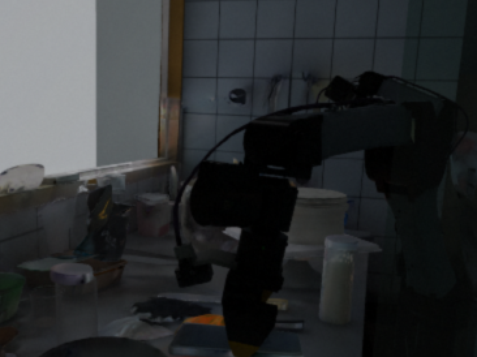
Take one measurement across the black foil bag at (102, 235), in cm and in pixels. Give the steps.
Actual size ≈ 14.9 cm
Endpoints: (96, 260), (112, 196)
Size in pixels = √((112 − 96)² + (260 − 196)²) = 66 px
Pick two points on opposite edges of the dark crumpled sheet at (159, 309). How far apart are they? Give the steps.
Actual size ≈ 17.5 cm
Endpoints: (130, 309), (212, 309)
Size in pixels = 212 − 130 = 82 px
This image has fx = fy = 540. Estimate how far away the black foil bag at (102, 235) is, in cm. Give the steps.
Distance from the camera = focal length × actual size ÷ size in pixels = 540 × 14.9 ÷ 66 = 121.9 cm
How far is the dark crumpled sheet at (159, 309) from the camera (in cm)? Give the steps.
Distance from the camera = focal length × actual size ÷ size in pixels = 540 × 17.5 ÷ 82 = 115.2 cm
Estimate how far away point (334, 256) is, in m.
1.084
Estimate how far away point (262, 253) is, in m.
0.624
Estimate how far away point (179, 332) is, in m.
0.693
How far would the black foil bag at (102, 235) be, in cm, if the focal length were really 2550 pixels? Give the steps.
Distance from the camera = focal length × actual size ÷ size in pixels = 2550 × 14.9 ÷ 66 = 575.7 cm
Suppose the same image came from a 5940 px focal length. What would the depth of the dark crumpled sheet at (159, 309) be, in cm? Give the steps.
Distance from the camera = focal length × actual size ÷ size in pixels = 5940 × 17.5 ÷ 82 = 1267.7 cm
